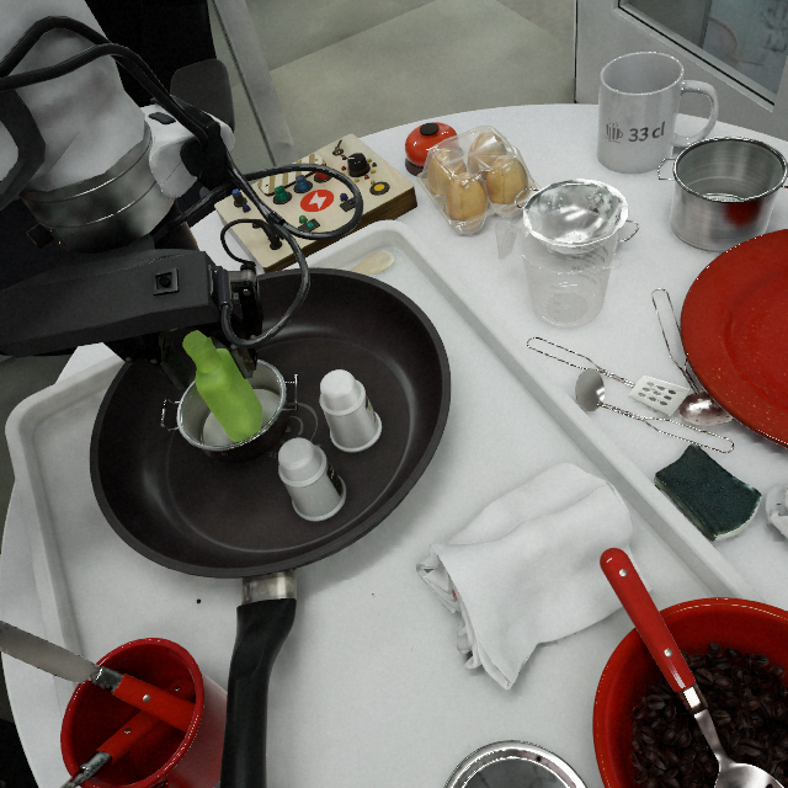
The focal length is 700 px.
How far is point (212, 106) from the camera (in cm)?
111.8
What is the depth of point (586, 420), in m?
0.556
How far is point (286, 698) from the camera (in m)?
0.495
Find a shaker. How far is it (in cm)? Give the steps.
Location: (304, 469)
Edge pixels: (287, 489), (332, 467)
Apparent size = √((332 - 287)² + (489 - 467)²) = 50 px
Actual size ≈ 3.8 cm
Depth = focal length · actual size / apparent size = 700 · 3.8 / 50 = 53.2 cm
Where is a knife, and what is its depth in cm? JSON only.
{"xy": [181, 717], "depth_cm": 46.6}
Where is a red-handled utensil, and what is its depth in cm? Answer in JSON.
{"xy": [633, 589], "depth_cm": 42.5}
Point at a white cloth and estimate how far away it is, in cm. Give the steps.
Location: (530, 555)
Edge pixels: (458, 624), (629, 509)
Apparent size = √((629 - 458)² + (624 - 509)²) = 206 px
Actual size ≈ 14.0 cm
Depth = focal length · actual size / apparent size = 700 · 14.0 / 206 = 47.6 cm
